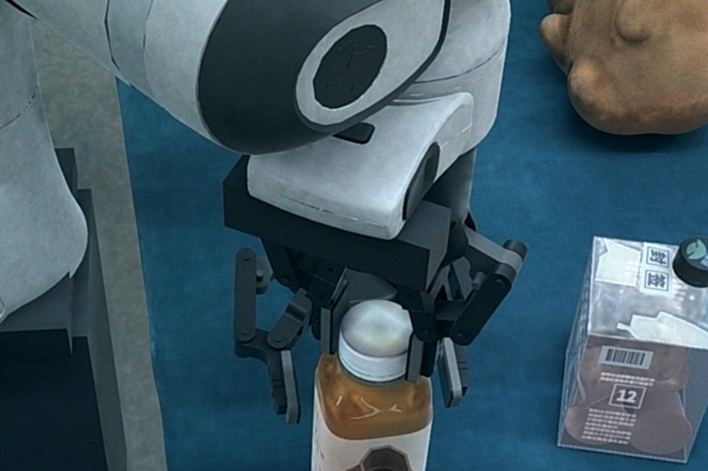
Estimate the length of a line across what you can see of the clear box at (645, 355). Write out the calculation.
Physical span ≈ 13.7 cm
Edges: (632, 455), (660, 243)
Span in the image = sqrt((660 - 632)^2 + (455 - 243)^2) = 214 px
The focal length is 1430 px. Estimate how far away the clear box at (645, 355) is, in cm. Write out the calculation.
Depth = focal length * physical span / span in the image = 1430 * 13.7 / 214 = 91.5 cm
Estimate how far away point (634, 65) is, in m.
1.03
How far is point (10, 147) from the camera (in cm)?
86.1
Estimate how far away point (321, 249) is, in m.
0.58
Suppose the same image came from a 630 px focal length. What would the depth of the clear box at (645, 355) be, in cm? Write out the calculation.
Depth = focal length * physical span / span in the image = 630 * 13.7 / 214 = 40.3 cm
